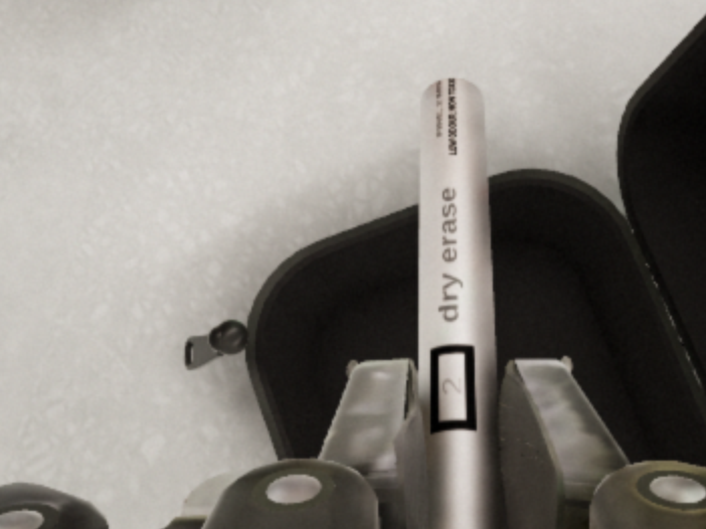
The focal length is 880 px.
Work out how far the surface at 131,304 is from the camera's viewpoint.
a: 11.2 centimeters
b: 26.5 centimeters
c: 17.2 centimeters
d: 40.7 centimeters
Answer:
b
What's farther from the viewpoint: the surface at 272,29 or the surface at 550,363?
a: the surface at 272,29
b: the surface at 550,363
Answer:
a
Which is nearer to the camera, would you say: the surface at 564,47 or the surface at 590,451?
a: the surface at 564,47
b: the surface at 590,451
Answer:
b
